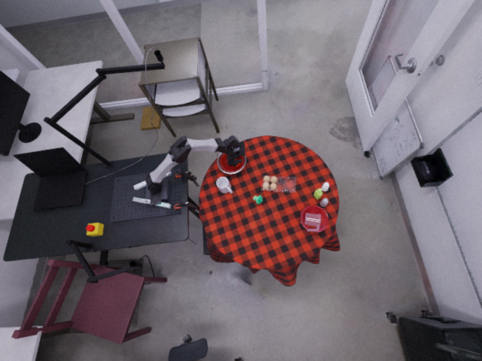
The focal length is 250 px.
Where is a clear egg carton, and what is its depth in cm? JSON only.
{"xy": [286, 182], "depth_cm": 164.9}
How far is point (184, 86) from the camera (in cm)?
233.7
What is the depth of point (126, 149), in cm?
283.2
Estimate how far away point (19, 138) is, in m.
2.099
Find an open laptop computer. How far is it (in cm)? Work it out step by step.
Location: (50, 164)
Edges: (47, 149), (57, 208)
Size in the image = √((57 − 47)² + (208 − 149)²) = 60 px
True size ≈ 38.4 cm
Depth = focal length × true size / size in the image = 250 × 38.4 / 60 = 160.0 cm
